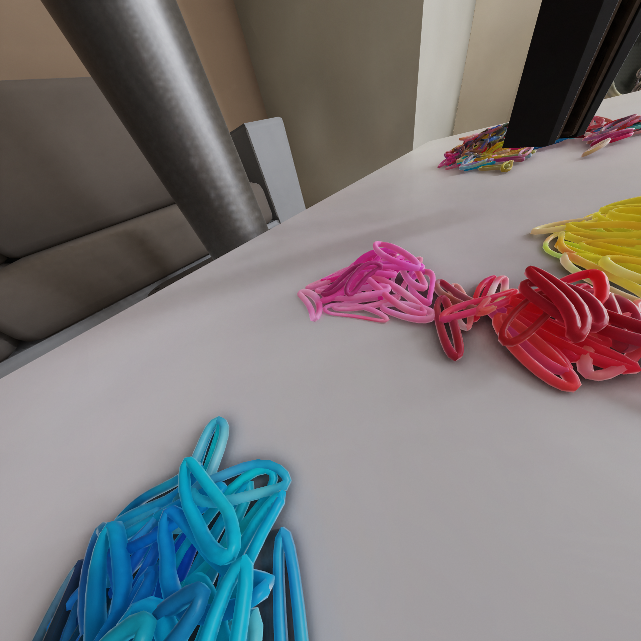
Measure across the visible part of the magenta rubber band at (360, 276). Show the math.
Physical span ≈ 1.9 cm
Opposite edges: (344, 292), (378, 260)
Apparent span = √((378 - 344)² + (292 - 260)²) = 47 px
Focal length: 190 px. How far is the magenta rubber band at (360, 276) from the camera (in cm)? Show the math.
Distance from the camera = focal length · physical span / apparent span = 190 · 1.9 / 47 = 7.7 cm
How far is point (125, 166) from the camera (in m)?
0.826
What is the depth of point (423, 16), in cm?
77.3
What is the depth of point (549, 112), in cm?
8.9
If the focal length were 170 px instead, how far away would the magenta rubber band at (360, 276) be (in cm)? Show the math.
Distance from the camera = focal length · physical span / apparent span = 170 · 1.9 / 47 = 6.9 cm
